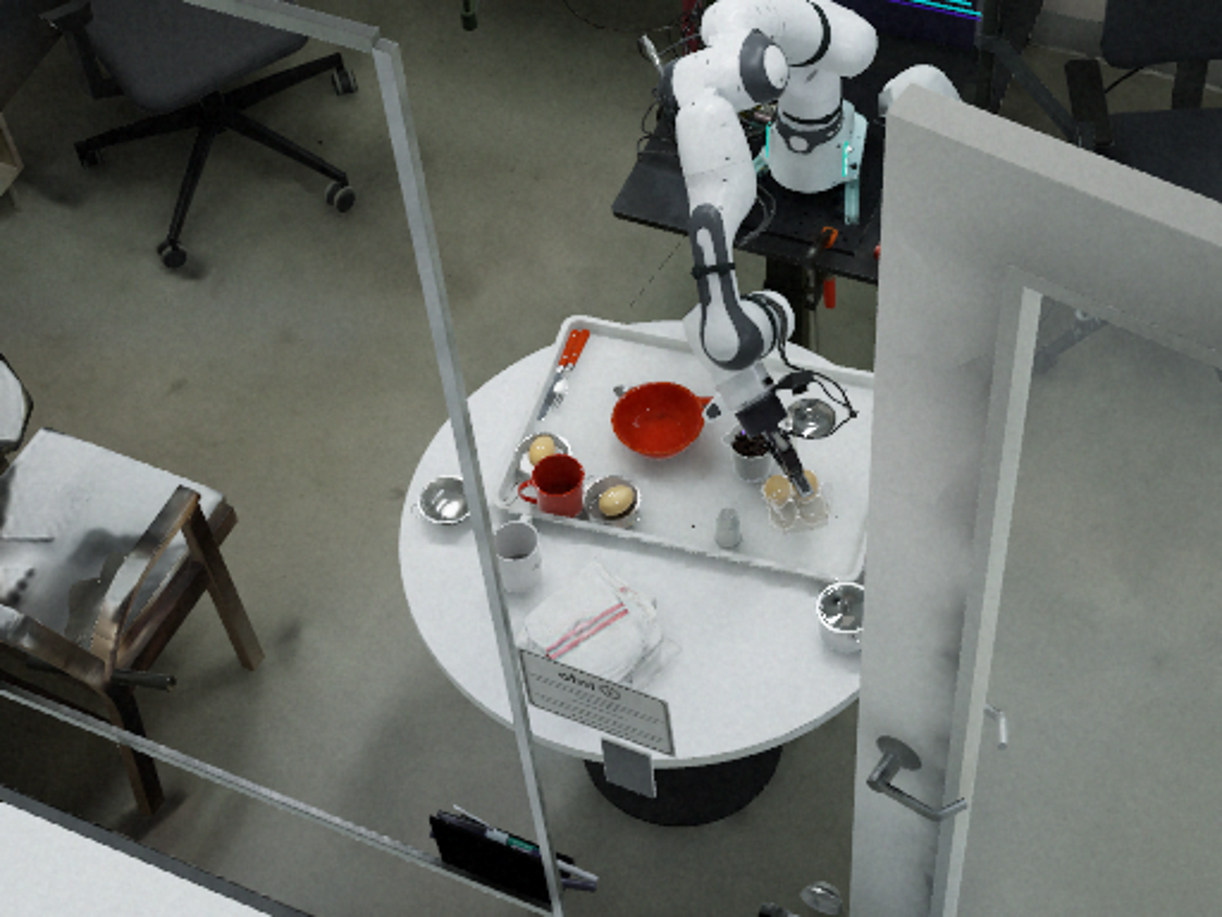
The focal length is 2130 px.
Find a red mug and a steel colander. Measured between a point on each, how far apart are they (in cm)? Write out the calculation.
Red mug: at (554, 495), depth ≈ 357.6 cm
Steel colander: at (445, 497), depth ≈ 368.3 cm
Gap across the image ≈ 19.3 cm
Depth gap = 368.3 − 357.6 = 10.7 cm
Total distance = √(gap across the image² + depth gap²) = √(19.3² + 10.7²) = 22.1 cm
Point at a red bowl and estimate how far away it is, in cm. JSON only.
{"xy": [647, 426], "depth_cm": 375.1}
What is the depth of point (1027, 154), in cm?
205.3
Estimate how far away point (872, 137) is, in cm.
399.8
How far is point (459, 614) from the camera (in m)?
3.55
